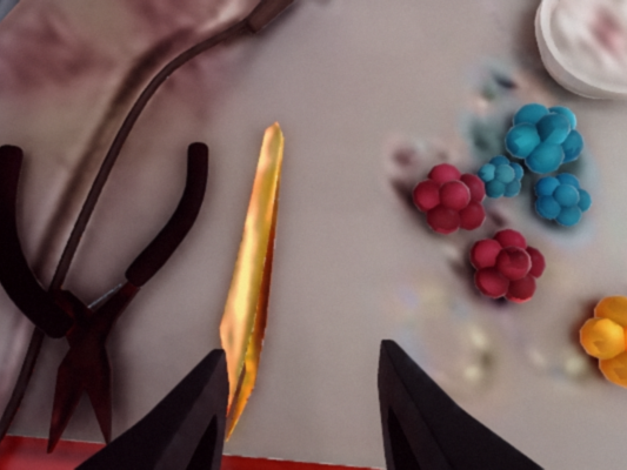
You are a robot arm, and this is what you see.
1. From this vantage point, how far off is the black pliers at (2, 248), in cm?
Approximately 16.6 cm.
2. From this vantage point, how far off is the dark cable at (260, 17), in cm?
Somewhere near 19.7 cm.
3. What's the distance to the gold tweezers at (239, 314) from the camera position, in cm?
The camera is 16.7 cm from the gold tweezers at (239, 314).
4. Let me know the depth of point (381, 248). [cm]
That's 17.8 cm.
